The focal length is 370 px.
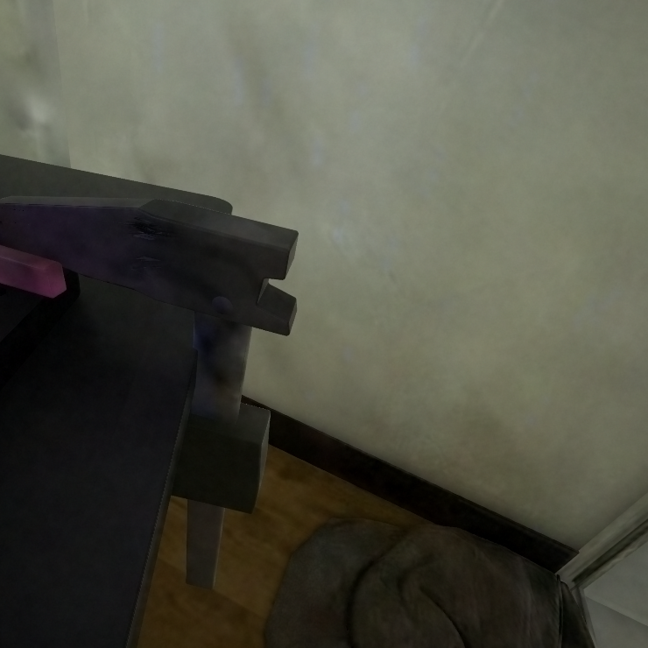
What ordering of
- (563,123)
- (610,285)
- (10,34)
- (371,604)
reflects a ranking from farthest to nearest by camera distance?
(10,34), (371,604), (610,285), (563,123)

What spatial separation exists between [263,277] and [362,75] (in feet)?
1.960

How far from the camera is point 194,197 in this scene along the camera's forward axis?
264 millimetres

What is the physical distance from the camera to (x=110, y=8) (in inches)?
25.29

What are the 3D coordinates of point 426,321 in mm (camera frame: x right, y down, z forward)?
(195, -4, 709)

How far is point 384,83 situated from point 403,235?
0.763 ft

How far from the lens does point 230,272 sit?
0.102 m

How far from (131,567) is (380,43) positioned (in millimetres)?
668

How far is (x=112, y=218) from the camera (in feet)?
0.328

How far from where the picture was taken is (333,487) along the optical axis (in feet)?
3.098

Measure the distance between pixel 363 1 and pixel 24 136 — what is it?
79.7 cm

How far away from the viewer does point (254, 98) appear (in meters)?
0.631

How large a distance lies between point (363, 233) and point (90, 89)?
615mm

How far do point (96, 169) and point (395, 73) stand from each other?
656 millimetres

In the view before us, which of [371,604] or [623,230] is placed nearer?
[623,230]

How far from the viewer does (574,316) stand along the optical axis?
0.620m

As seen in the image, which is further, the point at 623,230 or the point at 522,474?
the point at 522,474

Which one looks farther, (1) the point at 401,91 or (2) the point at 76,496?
(1) the point at 401,91

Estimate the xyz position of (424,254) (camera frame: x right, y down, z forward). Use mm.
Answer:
(177, -123, 654)

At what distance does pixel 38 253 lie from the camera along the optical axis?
4.34 inches

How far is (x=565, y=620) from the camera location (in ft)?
2.562

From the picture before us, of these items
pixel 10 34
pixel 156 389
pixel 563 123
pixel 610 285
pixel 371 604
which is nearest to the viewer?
pixel 156 389

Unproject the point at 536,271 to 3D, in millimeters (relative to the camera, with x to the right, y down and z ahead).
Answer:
(347, -87, 608)
